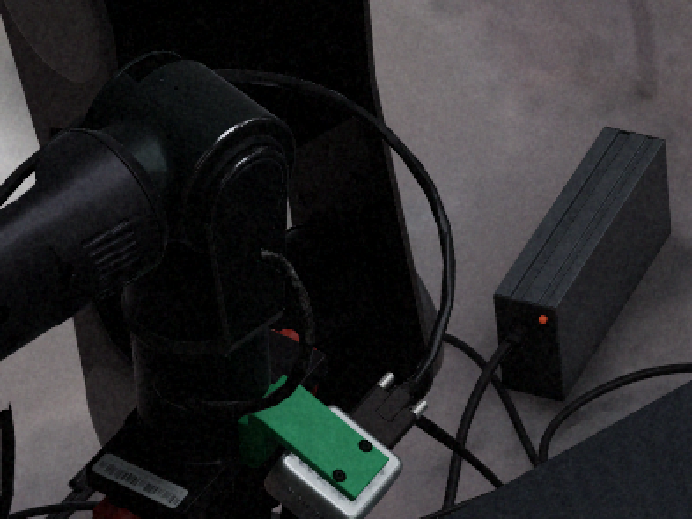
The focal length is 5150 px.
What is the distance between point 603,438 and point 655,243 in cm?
152.0

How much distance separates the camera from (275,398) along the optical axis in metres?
2.061

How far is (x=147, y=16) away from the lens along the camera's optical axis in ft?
8.497

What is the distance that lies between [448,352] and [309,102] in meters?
1.269

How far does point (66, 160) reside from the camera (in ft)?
6.576

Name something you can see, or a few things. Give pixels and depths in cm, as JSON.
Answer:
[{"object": "charger", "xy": [548, 289], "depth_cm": 388.2}]

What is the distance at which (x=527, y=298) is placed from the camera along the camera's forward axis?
3.875 metres

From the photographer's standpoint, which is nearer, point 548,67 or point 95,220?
point 95,220

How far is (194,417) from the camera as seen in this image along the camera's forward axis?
6.956ft

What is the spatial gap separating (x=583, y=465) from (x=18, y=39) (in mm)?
391

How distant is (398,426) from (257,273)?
117mm

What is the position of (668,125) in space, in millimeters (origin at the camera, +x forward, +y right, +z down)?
(4167, 261, -108)

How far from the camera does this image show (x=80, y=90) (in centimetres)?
263.4

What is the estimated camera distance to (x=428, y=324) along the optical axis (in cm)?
282.2

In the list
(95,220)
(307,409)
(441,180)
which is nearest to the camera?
(95,220)

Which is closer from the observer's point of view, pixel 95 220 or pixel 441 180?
pixel 95 220

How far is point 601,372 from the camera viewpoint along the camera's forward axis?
12.947 feet

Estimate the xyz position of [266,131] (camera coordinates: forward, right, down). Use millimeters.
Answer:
(2029, -31, -51)
